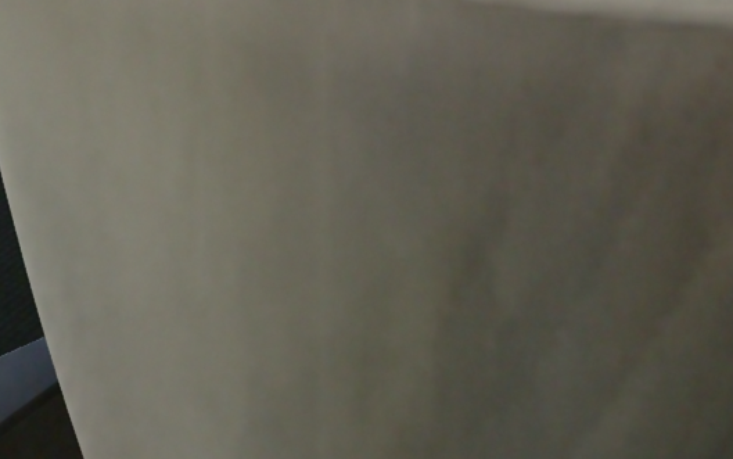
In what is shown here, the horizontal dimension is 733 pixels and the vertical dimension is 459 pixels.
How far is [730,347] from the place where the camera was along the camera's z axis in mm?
42

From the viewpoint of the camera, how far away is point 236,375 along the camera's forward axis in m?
0.050

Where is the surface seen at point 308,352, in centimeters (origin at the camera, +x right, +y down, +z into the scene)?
(-0.3, 0.5, 4.6)

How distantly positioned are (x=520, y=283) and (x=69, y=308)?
0.095 feet

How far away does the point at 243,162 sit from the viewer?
0.042 metres

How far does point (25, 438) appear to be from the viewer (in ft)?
0.265

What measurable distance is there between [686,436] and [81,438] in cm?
4.4

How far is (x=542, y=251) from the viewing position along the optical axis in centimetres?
3.9

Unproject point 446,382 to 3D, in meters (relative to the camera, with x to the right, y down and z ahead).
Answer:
(0.003, 0.007, 0.044)

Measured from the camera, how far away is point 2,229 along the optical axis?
0.225 metres

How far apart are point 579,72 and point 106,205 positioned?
0.024 m

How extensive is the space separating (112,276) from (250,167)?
14 mm

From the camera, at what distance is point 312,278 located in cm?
4.3

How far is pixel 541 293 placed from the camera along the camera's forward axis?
0.040 meters

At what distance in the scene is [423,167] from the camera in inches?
1.51

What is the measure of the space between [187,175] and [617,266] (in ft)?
0.059

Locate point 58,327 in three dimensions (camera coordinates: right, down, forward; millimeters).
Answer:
(-18, 6, 62)
